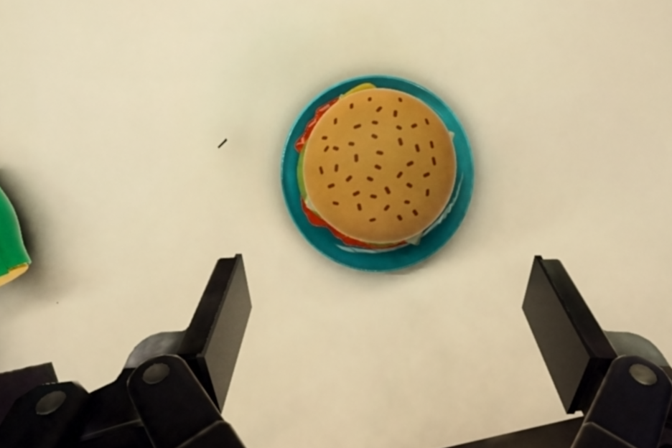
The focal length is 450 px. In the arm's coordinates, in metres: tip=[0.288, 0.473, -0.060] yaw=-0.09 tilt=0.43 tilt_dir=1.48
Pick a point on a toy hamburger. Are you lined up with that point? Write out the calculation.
Toy hamburger: at (376, 144)
Where the gripper would land: (382, 238)
Gap right in the image ≈ -0.002 m
Gap up in the image ≈ 0.037 m
Image right, in the arm's axes = (cos(yaw), sin(yaw)) = (cos(-0.09), sin(-0.09)) = (0.996, -0.090)
Image up, in the arm's axes = (-sin(yaw), cos(yaw)) = (0.090, 0.996)
Move = gap right × image right + gap up × image up = -0.002 × (0.996, -0.090) + 0.037 × (0.090, 0.996) = (0.001, 0.037) m
Target = tip + move = (0.288, 0.473) + (0.001, 0.037) = (0.289, 0.510) m
Distance to move = √(0.001² + 0.037²) = 0.037 m
Lined up (within 0.02 m)? 0.037 ≥ 0.02, so no
